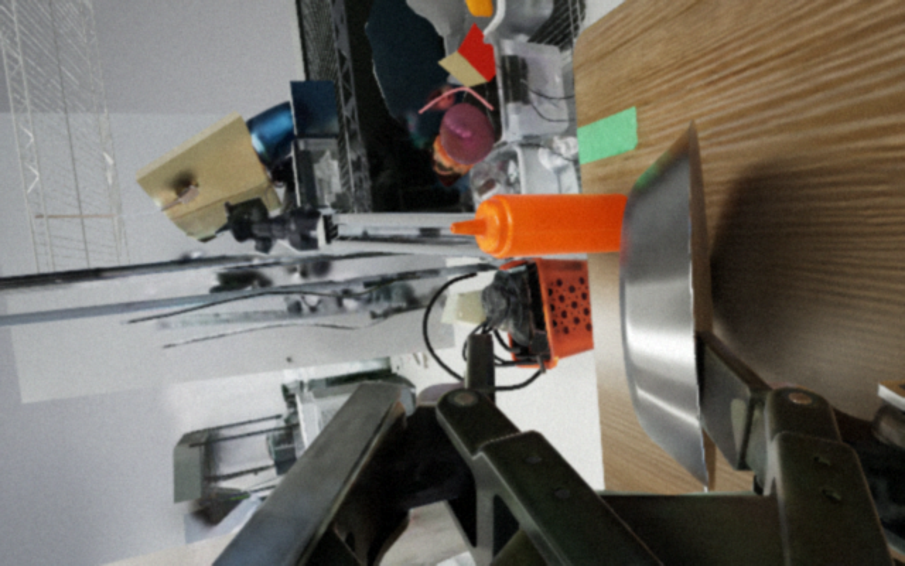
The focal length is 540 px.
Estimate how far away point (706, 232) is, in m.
0.26
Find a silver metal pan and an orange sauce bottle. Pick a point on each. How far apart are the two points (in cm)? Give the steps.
Silver metal pan: pixel (662, 326), depth ≈ 15.7 cm
Orange sauce bottle: pixel (522, 224), depth ≈ 28.1 cm
Offset across the image ≈ 4.9 cm
Depth offset = 28.1 - 15.7 = 12.4 cm
Total distance = √(offset across the image² + depth offset²) = √(4.9² + 12.4²) = 13.3 cm
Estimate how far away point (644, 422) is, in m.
0.18
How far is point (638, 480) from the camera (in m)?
0.34
